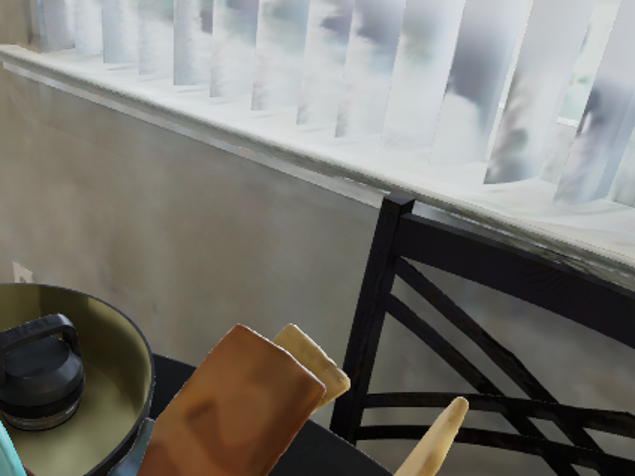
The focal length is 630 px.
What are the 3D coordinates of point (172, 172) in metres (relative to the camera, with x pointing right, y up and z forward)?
(-0.240, 0.107, 1.017)

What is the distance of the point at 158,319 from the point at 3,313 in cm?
60.8

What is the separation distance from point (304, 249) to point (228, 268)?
169 millimetres

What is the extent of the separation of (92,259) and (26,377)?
31.71 inches

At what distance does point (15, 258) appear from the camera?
145.3cm

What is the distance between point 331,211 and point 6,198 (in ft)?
2.931

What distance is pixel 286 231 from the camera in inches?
36.24

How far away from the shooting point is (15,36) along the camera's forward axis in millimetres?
1139

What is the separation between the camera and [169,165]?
1.015 m

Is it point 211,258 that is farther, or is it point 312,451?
point 211,258

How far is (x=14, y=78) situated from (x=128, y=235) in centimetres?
39.7

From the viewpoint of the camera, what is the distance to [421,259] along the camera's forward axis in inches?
27.98

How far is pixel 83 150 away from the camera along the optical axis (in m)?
1.138

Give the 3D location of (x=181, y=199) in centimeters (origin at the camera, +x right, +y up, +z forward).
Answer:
(-22.7, 6.4, 102.7)

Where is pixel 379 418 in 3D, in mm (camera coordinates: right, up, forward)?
(89, -267, 941)

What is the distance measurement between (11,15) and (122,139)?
0.344m

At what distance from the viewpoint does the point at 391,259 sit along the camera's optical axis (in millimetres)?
711

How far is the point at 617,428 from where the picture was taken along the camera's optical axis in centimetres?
65.1

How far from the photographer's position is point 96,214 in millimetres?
1186
